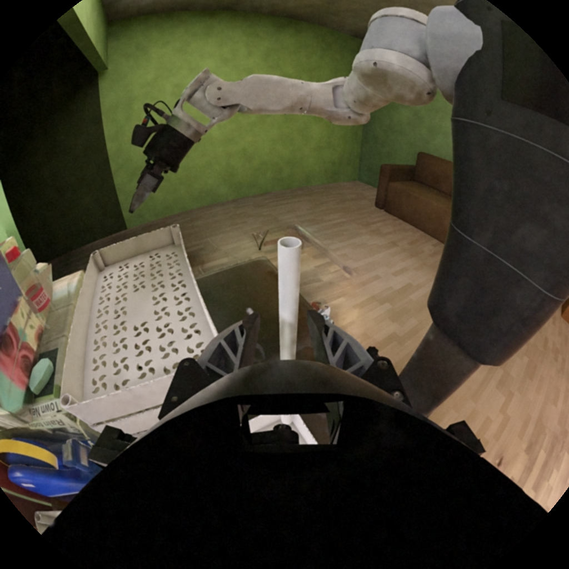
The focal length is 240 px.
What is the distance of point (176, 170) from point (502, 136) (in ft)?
1.55

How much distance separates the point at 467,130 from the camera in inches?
5.50

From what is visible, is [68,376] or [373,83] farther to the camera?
[373,83]

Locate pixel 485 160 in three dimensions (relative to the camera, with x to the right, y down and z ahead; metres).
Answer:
(0.175, -0.108, 0.137)

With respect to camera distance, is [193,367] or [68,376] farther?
[68,376]

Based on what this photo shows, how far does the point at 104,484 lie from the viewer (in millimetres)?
10

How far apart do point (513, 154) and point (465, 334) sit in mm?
204

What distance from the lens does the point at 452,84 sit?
0.14 m

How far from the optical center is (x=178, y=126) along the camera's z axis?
1.051 ft

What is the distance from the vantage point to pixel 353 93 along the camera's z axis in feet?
1.06

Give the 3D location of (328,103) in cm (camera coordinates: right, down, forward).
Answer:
(9.3, -38.6, 40.7)

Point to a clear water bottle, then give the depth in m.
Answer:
[20, 271], 0.193 m

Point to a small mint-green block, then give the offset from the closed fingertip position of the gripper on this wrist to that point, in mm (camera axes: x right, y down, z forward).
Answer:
(37, 385), offset (-324, 109, 21)

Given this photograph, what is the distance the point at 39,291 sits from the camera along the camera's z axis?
9.09 inches

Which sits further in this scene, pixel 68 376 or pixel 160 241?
pixel 160 241

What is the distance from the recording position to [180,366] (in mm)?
87

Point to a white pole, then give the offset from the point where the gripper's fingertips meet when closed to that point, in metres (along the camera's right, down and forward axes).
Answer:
[288, 292], offset (0.003, -0.020, -0.011)

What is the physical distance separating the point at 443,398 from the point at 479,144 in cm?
35.7

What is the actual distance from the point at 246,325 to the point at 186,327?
205 mm

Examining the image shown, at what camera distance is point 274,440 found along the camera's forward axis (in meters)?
0.06

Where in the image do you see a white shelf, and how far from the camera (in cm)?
(123, 403), 18.8 cm
